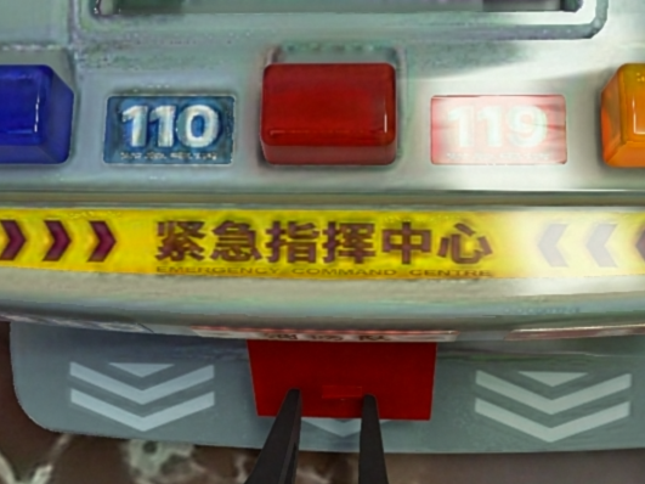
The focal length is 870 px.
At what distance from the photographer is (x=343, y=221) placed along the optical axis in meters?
0.19

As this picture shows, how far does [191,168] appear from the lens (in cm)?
18.4

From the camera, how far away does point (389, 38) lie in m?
0.18

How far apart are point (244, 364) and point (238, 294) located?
0.11 m

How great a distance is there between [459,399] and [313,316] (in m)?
0.12

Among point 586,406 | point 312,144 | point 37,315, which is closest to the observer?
point 312,144

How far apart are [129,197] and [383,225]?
0.181ft

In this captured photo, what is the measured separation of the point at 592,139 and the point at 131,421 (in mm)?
191

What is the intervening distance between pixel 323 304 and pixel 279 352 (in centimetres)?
6.9

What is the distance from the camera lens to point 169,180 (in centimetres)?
18.3

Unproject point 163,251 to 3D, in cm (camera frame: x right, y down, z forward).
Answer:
(-3.5, 0.2, 18.9)

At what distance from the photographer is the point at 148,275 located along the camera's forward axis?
0.19m

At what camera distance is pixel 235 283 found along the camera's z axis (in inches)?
7.39

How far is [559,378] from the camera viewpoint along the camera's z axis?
290 mm

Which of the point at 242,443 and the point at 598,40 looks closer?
the point at 598,40

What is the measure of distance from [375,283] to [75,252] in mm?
66

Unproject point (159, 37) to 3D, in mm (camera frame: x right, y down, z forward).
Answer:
(-35, -44, 188)

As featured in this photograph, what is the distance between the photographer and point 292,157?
178 mm

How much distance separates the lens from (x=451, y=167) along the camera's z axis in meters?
0.18

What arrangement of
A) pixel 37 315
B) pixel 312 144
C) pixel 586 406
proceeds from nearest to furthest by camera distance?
pixel 312 144, pixel 37 315, pixel 586 406

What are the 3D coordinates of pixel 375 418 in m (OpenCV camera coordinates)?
(0.015, 0.050, 0.247)

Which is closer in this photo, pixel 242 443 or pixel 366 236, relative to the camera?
pixel 366 236

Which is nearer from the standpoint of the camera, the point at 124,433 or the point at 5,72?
the point at 5,72
